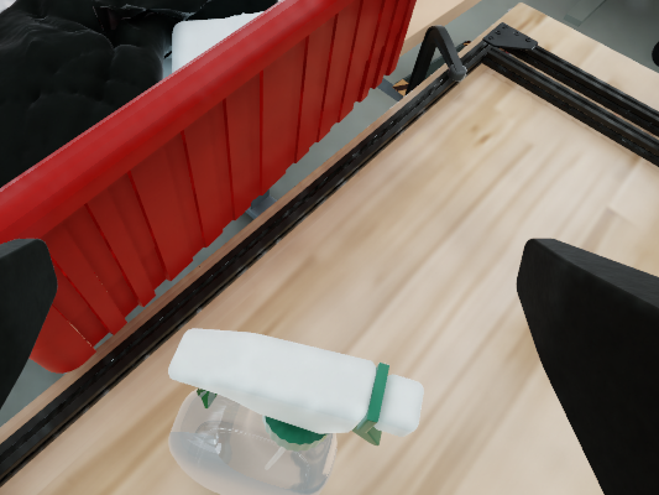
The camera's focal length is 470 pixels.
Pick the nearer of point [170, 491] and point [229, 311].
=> point [170, 491]
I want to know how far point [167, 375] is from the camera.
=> about 410 millimetres
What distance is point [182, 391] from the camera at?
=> about 404 millimetres
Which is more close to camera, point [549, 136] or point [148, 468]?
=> point [148, 468]
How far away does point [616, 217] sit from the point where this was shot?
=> about 567 millimetres
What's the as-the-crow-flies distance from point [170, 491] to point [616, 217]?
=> about 558 millimetres
